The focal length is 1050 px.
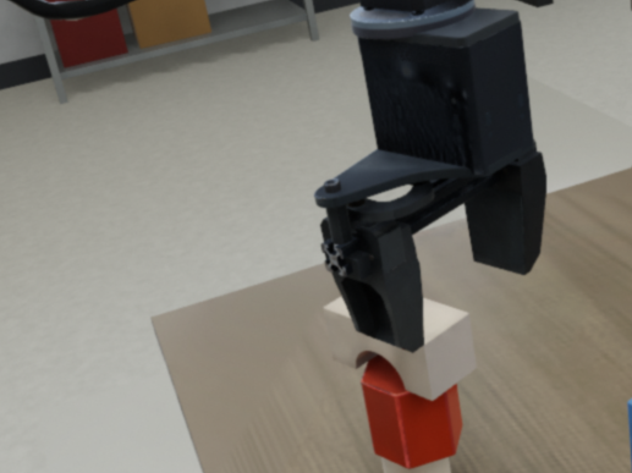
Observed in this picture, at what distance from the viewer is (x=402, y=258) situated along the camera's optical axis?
33.4cm

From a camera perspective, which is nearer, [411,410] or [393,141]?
[393,141]

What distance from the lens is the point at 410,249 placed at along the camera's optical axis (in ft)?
1.10

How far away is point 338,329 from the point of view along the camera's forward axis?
18.60 inches

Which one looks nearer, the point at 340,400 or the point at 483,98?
the point at 483,98

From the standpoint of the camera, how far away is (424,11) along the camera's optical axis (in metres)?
0.32

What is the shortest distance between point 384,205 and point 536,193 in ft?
0.24

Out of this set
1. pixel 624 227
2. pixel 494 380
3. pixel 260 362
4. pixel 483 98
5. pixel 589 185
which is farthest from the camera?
pixel 589 185

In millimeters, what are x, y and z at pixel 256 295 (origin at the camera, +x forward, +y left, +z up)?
(717, 41, -40)

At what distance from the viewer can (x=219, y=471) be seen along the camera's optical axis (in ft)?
1.79

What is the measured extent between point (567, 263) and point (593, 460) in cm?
20.2

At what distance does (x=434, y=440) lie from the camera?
0.47 meters

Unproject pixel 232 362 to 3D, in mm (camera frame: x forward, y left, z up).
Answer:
(643, 51, -77)

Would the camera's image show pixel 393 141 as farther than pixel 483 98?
Yes

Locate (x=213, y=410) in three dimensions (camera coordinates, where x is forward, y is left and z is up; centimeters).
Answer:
(60.0, 5.8, -9.9)

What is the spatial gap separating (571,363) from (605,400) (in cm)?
3.9

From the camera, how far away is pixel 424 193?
1.086 feet

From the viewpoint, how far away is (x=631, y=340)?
584 mm

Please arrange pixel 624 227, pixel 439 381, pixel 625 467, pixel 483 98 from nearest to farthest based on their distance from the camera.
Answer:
pixel 483 98, pixel 439 381, pixel 625 467, pixel 624 227

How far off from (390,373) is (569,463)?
4.16 inches

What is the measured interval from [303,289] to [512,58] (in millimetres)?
411

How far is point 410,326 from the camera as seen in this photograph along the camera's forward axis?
1.141ft

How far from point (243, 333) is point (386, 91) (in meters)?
0.36
